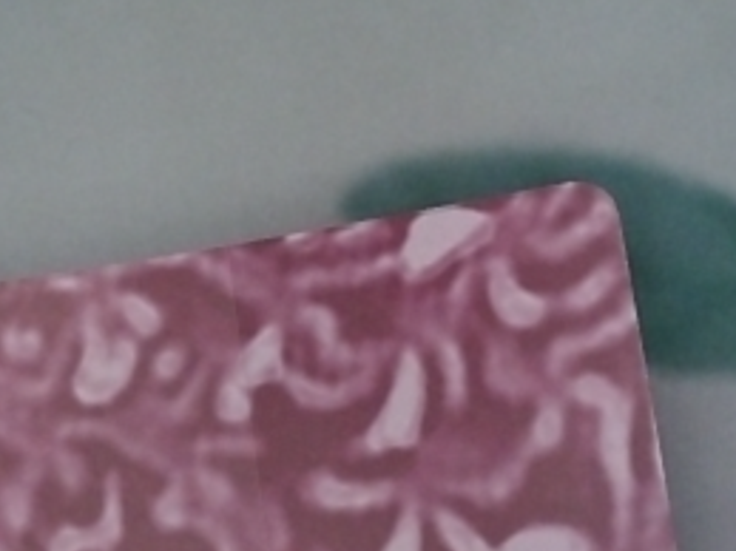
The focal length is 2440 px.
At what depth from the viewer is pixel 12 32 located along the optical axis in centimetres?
19.7

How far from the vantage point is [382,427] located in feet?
0.604

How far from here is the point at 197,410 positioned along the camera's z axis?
18.6cm

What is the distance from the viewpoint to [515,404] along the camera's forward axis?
7.21 inches

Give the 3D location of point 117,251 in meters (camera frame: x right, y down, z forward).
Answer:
(-0.020, -0.002, 0.193)

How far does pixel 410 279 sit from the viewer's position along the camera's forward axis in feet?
0.612

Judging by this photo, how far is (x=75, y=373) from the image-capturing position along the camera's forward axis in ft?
0.614

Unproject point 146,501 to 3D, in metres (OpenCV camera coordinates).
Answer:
(-0.017, 0.017, 0.184)

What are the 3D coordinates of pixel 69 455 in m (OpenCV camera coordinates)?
(-0.023, 0.014, 0.185)

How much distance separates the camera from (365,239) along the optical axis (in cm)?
18.8

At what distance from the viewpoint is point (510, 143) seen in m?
0.195

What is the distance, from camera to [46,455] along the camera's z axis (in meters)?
0.185
